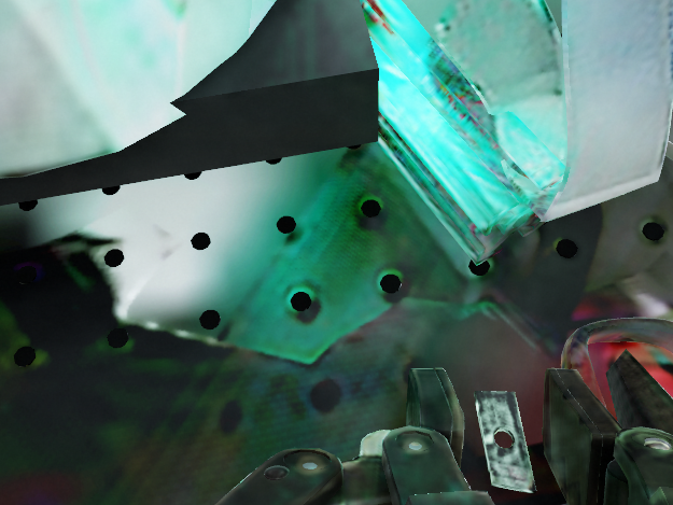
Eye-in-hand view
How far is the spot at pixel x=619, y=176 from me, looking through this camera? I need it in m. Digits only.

0.167

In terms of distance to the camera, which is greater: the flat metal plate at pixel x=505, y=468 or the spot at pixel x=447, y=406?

flat metal plate at pixel x=505, y=468

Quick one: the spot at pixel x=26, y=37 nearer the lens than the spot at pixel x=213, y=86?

yes

